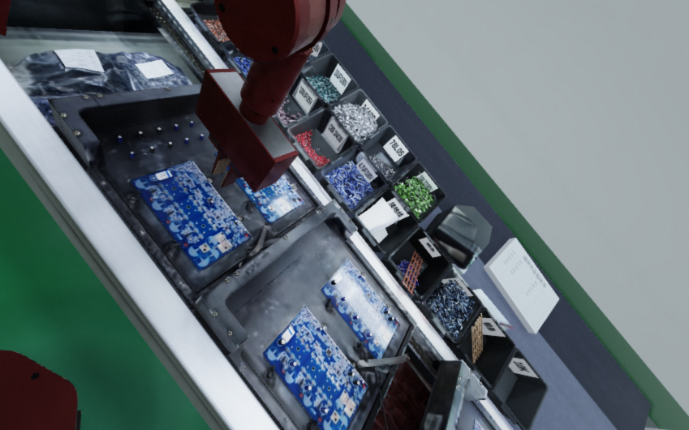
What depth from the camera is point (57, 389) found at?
56.1 centimetres

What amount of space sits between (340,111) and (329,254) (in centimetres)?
34.9

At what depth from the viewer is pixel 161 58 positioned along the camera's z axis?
0.546m

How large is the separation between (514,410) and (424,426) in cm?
32.5

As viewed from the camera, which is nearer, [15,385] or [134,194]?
[134,194]

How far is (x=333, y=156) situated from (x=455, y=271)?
15.84 inches

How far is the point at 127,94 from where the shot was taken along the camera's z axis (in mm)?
343

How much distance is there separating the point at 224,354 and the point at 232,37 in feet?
1.179

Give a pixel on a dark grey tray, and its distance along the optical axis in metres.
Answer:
(264, 284), 0.396 metres

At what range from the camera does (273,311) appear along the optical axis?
38.7 centimetres

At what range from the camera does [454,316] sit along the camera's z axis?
60.6cm

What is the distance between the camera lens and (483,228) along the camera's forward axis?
2.232ft

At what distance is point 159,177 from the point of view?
0.366m

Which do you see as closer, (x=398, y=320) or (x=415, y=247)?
(x=398, y=320)

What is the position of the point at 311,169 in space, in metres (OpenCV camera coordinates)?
(-0.082, -0.109, 0.599)

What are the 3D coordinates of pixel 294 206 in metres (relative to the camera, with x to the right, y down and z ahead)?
(-0.100, -0.018, 0.496)

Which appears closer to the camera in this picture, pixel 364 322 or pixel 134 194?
pixel 134 194

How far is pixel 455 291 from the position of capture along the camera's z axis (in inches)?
24.55
